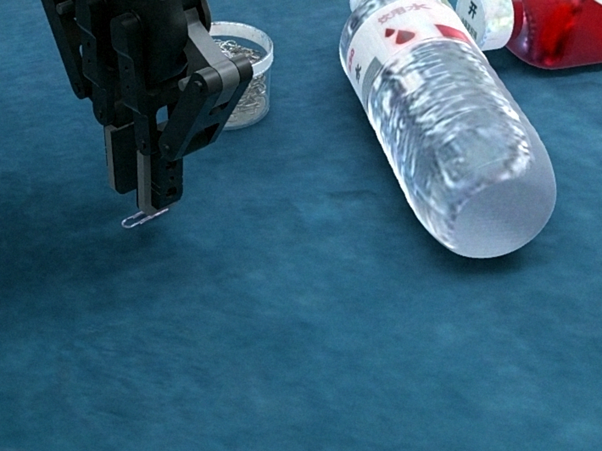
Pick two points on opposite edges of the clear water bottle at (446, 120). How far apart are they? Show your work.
Actual size ≈ 6.6 cm
Opposite edges: (384, 152), (508, 90)
Apparent size = √((508 - 384)² + (152 - 90)²) = 139 px
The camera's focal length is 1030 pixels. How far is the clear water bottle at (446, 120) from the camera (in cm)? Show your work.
Distance = focal length × actual size / apparent size = 1030 × 6.6 / 139 = 48.9 cm
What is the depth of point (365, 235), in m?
0.521
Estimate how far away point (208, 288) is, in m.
0.490
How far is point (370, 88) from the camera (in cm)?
55.2
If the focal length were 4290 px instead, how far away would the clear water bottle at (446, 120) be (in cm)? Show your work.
Distance = focal length × actual size / apparent size = 4290 × 6.6 / 139 = 203.7 cm
